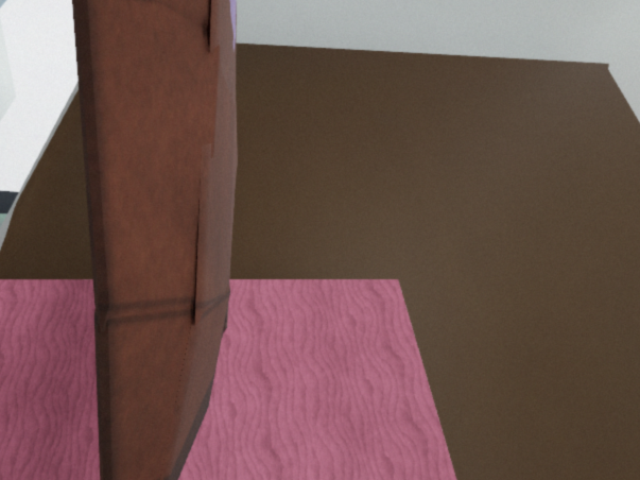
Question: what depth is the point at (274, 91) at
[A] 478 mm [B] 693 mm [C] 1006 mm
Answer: C

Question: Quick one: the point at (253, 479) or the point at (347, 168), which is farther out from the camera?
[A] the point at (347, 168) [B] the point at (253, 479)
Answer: A

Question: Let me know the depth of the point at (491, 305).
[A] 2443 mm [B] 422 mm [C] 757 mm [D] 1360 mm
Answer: C

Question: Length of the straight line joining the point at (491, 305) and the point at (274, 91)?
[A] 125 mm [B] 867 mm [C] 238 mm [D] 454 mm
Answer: D

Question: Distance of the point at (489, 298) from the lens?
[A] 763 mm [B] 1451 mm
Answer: A

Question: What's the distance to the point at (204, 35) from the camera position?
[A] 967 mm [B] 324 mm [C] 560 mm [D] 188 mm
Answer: D

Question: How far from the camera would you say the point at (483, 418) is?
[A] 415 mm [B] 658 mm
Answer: B

